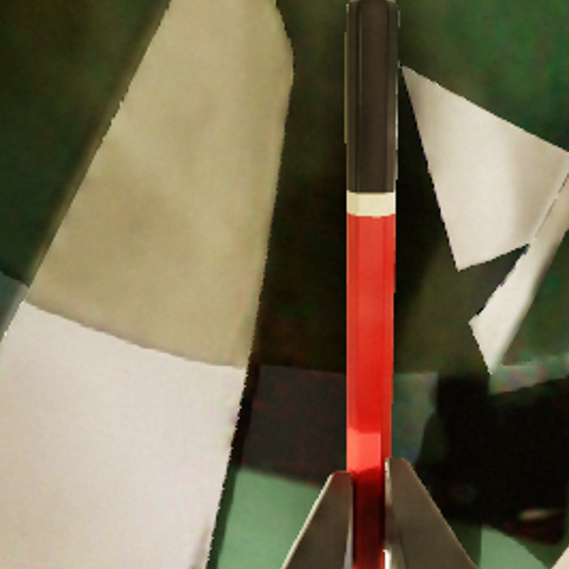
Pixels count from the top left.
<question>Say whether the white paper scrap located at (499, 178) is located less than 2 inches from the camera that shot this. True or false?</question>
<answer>false</answer>
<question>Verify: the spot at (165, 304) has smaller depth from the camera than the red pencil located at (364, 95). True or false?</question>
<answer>false</answer>
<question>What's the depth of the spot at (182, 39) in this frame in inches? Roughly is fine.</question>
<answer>4</answer>
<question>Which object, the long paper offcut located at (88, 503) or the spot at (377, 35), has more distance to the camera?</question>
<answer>long paper offcut located at (88, 503)</answer>
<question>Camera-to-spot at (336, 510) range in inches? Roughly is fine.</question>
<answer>4</answer>
